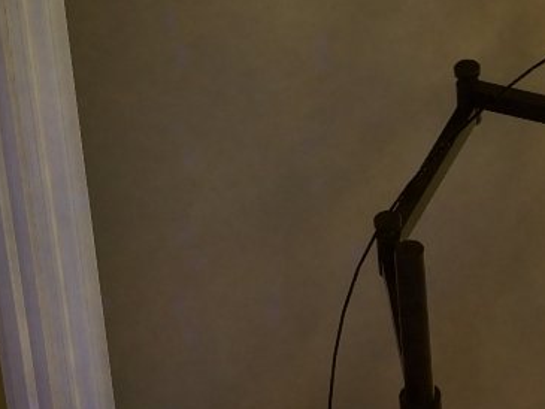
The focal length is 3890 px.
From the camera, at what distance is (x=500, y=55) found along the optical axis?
178.30 inches

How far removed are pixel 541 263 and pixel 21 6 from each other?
102.3 cm

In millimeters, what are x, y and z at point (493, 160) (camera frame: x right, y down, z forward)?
(262, -52, 4613)

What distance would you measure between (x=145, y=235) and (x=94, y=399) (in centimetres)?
20.2

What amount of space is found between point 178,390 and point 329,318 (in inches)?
8.75

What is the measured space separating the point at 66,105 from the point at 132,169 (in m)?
0.16

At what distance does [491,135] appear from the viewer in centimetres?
458.9

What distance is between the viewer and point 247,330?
175.93 inches

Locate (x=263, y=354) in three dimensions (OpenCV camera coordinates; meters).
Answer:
(-0.010, 0.174, 4.508)

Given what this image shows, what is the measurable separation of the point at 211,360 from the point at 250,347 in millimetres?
57

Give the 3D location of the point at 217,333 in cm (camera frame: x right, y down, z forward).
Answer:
(-6.3, 14.7, 443.7)

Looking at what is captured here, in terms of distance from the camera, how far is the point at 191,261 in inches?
171.22

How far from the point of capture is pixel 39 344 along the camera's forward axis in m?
4.27

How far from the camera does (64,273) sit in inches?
166.03

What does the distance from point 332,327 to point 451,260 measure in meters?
0.18

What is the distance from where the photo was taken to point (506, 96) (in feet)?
13.54

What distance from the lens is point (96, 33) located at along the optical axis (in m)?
4.08

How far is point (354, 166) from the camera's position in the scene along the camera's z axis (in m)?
4.45
